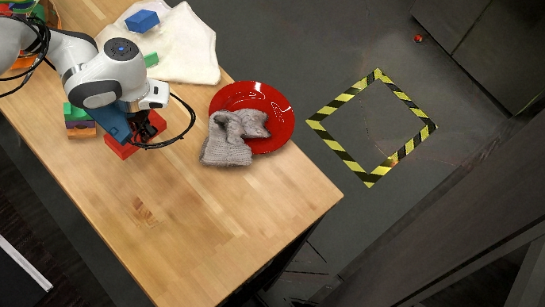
From the camera, how far is the light orange block seen at <71, 132>, in m? Roughly is fine. Just the number.
Answer: 1.5
Need depth of the surface at <11, 55> from the camera. (Unit: m) Roughly is fine. Just the number.
Answer: 1.0
So how far away from us is the grey cloth seen at <214, 150> in this picture, in m? Roughly is fine. Just the number.
Answer: 1.5
Can you tell me whether the surface at <397, 191> or the surface at <263, 220> is closer to the camera?
Answer: surface at <263, 220>
What's the range from the camera to the blue block seen at <144, 22>, in m? Roughly is fine. Just the number.
Answer: 1.6
I need the actual distance from the grey cloth seen at <214, 150> to the light orange block seen at <71, 132>, not the on-screen one. (Unit: m) Roughly is fine. Just the number.
Answer: 0.4
Camera-to-surface at <285, 187> range, in m? Roughly is fine. Just the number.
Answer: 1.5
